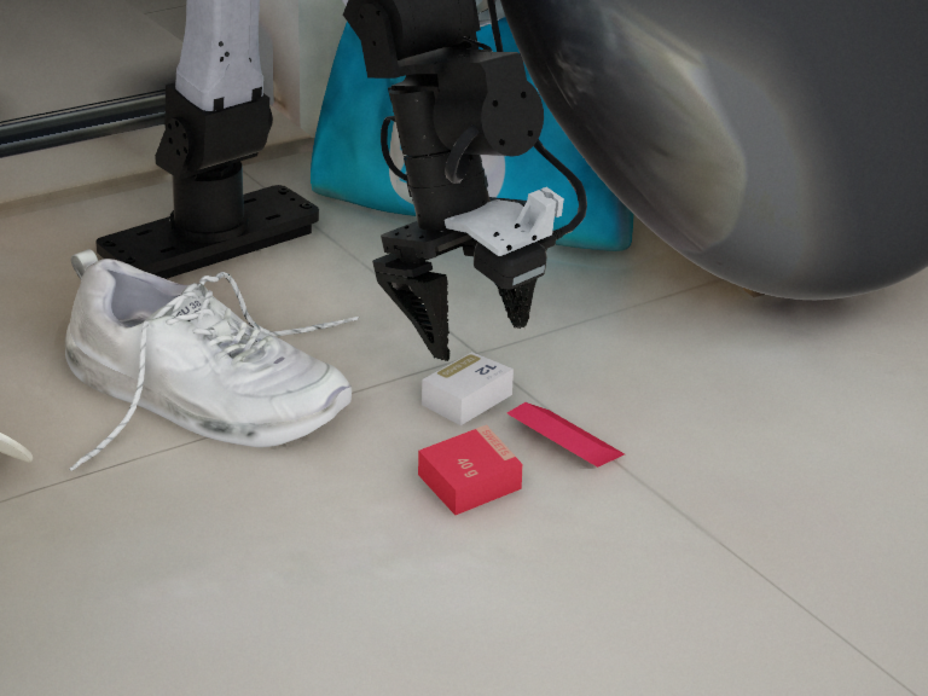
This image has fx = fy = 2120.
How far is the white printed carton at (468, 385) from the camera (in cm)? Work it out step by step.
Actual size: about 6.9 cm
Opposite edges: (430, 409), (504, 364)
Size in the image = sqrt((504 - 430)^2 + (409 - 364)^2) = 87 px
Distance from the camera = focal length * actual size / size in the image = 2120 * 6.9 / 87 = 168.1 cm
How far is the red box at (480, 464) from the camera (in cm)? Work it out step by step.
Actual size: about 6.7 cm
Opposite edges: (429, 486), (512, 452)
Size in the image = sqrt((512 - 429)^2 + (486 - 452)^2) = 90 px
Distance from the camera = focal length * actual size / size in the image = 2120 * 6.7 / 90 = 157.8 cm
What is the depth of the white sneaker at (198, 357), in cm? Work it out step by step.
Actual size: about 10.4 cm
Opposite edges: (171, 420), (222, 303)
Size in the image = sqrt((222 - 171)^2 + (420 - 303)^2) = 128 px
Distance from the camera = focal length * actual size / size in the image = 2120 * 10.4 / 128 = 172.2 cm
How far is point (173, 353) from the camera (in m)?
1.645
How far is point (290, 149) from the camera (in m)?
2.087
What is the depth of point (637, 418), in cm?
167.7
